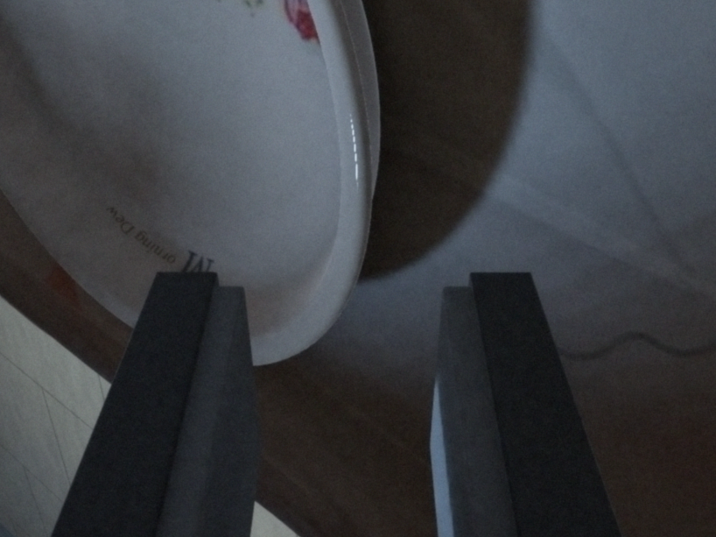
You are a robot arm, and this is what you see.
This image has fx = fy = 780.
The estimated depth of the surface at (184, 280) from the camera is 84 millimetres.
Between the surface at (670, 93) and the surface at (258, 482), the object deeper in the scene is the surface at (258, 482).
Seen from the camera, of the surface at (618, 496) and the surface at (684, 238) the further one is the surface at (618, 496).
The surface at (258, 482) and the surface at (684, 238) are 195 millimetres apart.
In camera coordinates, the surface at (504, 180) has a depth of 150 millimetres.
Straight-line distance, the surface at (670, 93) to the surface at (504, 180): 37 millimetres.
